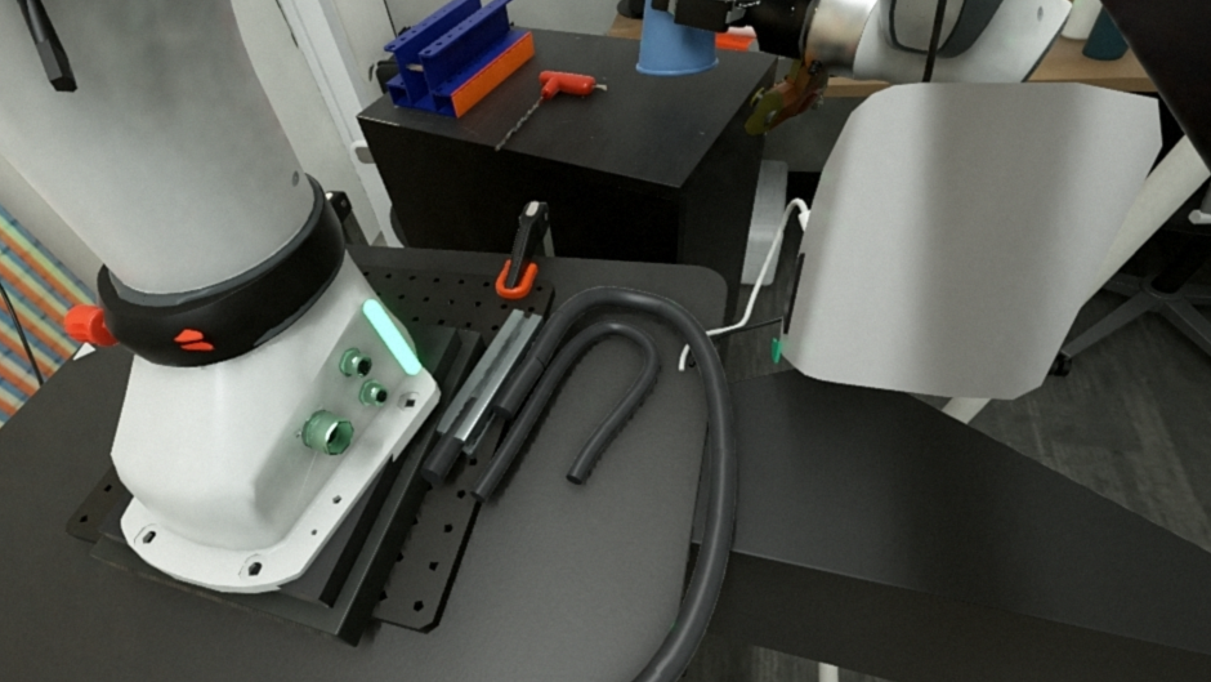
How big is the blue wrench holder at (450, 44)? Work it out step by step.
True span ≈ 20.6 cm
Edge pixels: (392, 101), (508, 22)
Span in pixels = √((508 − 392)² + (101 − 22)²) = 140 px
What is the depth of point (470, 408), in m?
0.41
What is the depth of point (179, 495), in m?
0.30
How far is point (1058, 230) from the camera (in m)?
0.25
